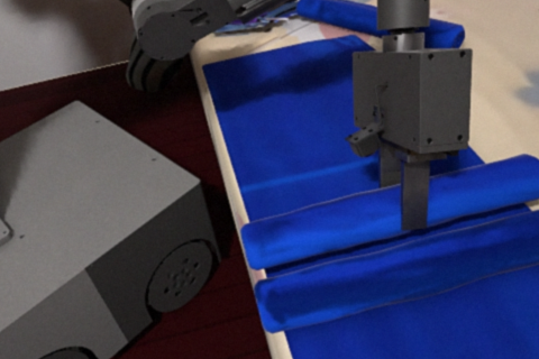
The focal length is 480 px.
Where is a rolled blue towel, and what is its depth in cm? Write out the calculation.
Location: (327, 232)
Edge pixels: (243, 247), (400, 209)
Apparent size = sqrt((400 - 243)**2 + (247 - 209)**2) = 162 px
True size ~ 15.8 cm
Distance = focal length * true size / apparent size = 480 * 15.8 / 162 = 46.8 cm
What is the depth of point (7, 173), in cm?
111.3
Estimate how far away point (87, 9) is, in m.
1.964
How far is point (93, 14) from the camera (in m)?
1.981
